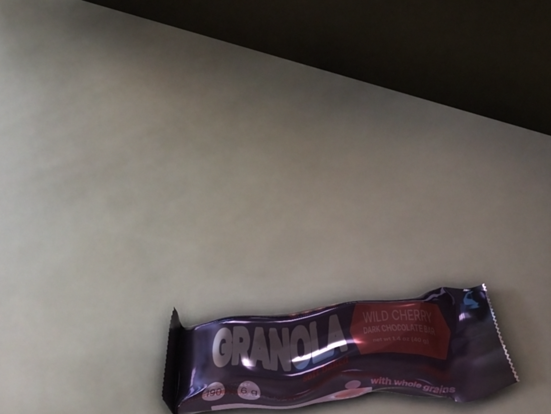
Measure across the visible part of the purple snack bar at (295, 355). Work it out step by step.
Real size ≈ 14.4 cm
Opposite edges: (165, 366), (502, 340)
Size in the image = √((502 - 165)² + (366 - 340)²) = 338 px
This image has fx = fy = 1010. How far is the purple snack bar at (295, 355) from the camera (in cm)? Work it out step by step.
Distance from the camera = focal length · real size / size in the image = 1010 · 14.4 / 338 = 43.0 cm
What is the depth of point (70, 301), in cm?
47.5
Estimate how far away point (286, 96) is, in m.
0.527
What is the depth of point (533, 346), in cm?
43.9
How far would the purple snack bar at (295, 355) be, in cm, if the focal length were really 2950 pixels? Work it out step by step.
Distance from the camera = focal length · real size / size in the image = 2950 · 14.4 / 338 = 125.7 cm
